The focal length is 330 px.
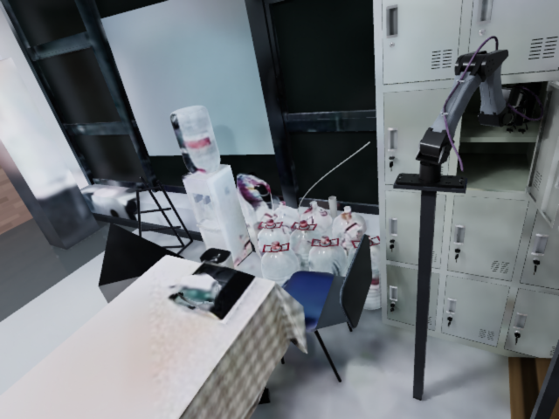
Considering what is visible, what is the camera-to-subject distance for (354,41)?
1982mm

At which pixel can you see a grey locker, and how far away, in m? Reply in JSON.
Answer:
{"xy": [489, 219], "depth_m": 1.406}

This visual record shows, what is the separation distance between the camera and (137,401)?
1.036m

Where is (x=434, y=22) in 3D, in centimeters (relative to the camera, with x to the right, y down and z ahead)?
(54.7, -66.1, 115.5)

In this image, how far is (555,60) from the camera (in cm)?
105.6

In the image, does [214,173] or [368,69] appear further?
[214,173]

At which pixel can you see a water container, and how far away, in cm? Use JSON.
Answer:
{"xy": [194, 127], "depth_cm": 222.6}

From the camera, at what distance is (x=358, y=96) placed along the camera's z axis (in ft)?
6.999

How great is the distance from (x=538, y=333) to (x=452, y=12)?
1.486 metres

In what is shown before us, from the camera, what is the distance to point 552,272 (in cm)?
139.3

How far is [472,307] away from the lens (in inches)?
65.56

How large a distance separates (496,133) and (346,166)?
1179 mm

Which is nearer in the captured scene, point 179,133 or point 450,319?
point 450,319

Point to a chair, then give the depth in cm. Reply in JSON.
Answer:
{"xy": [320, 298], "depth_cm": 175.2}

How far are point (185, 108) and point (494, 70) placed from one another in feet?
6.338

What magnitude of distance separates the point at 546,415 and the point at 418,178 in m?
1.100

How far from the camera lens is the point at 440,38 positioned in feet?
3.842

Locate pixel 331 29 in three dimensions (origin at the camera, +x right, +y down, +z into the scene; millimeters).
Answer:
(319, -1106, 2008)

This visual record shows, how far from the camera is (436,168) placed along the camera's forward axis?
3.289ft

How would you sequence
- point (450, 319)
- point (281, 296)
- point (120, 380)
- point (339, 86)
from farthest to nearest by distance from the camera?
point (339, 86) → point (450, 319) → point (281, 296) → point (120, 380)
